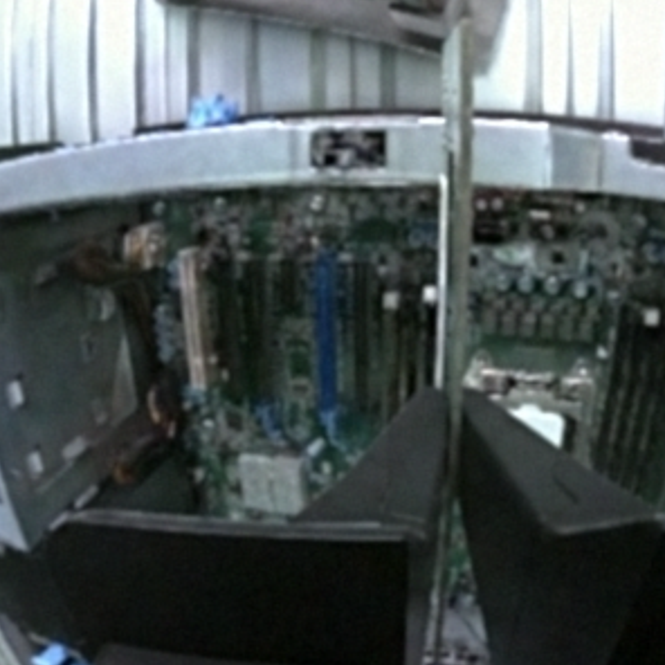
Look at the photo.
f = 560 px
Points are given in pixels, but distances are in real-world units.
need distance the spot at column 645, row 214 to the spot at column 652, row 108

2.5 inches

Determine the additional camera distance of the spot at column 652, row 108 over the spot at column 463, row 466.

6.4 inches

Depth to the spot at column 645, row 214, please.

9.8 inches

